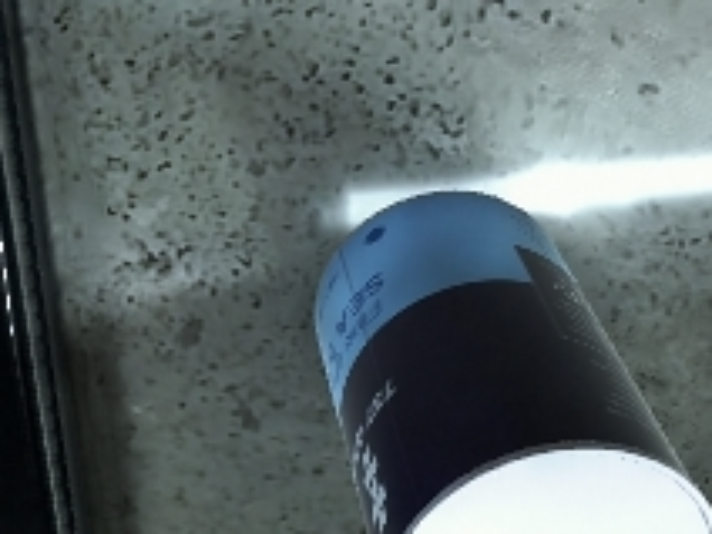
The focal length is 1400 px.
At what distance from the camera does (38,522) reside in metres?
0.412

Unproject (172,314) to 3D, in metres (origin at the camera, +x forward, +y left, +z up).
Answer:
(0.453, 0.060, -0.015)

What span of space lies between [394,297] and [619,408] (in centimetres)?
8.1

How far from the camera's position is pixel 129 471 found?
482 mm

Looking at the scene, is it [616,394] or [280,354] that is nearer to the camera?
[616,394]

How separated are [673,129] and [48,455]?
0.219 meters

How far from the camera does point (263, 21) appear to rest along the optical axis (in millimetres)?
410

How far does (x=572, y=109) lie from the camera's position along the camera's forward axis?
44.0 centimetres

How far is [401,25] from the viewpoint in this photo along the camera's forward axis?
41.7 centimetres

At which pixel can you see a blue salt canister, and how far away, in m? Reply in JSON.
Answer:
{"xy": [488, 381], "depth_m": 0.358}

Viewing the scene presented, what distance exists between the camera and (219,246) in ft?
1.457

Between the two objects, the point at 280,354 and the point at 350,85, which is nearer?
the point at 350,85

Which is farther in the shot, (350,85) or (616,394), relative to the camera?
(350,85)

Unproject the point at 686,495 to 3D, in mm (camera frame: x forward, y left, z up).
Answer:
(344, -81, -56)

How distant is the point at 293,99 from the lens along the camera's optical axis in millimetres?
423

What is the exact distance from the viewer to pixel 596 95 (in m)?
0.439

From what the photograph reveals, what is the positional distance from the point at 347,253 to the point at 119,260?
7.2 cm

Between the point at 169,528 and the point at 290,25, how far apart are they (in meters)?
0.191
